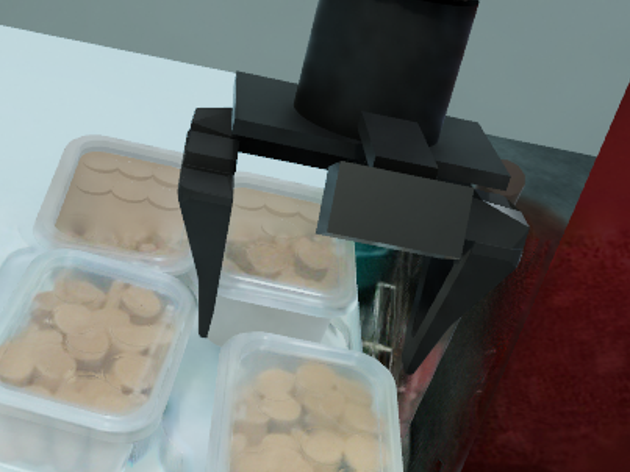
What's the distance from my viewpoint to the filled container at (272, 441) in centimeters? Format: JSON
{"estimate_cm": 46.6}
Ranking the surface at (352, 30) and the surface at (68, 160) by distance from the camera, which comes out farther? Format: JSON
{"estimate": "surface at (68, 160)"}
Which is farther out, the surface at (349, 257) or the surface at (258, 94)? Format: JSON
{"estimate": "surface at (349, 257)"}
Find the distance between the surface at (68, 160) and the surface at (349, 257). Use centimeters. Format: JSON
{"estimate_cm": 15.7}
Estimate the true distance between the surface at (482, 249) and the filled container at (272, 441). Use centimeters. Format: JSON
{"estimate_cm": 11.6}
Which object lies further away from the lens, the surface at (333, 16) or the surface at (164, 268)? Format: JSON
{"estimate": "surface at (164, 268)"}
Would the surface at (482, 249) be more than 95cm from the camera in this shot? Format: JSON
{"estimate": false}
